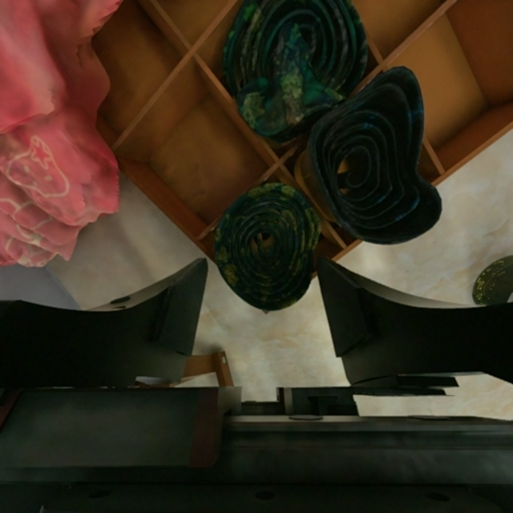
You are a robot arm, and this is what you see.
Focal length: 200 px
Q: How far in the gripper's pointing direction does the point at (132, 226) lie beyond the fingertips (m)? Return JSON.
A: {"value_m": 0.059}
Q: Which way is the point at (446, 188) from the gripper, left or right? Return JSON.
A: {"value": "right"}
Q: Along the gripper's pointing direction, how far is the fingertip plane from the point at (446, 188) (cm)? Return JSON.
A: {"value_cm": 7.8}
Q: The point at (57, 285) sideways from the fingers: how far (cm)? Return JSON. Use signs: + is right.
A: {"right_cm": -27.3}
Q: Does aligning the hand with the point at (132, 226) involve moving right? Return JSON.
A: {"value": false}
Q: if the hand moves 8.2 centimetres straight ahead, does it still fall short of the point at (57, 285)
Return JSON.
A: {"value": false}
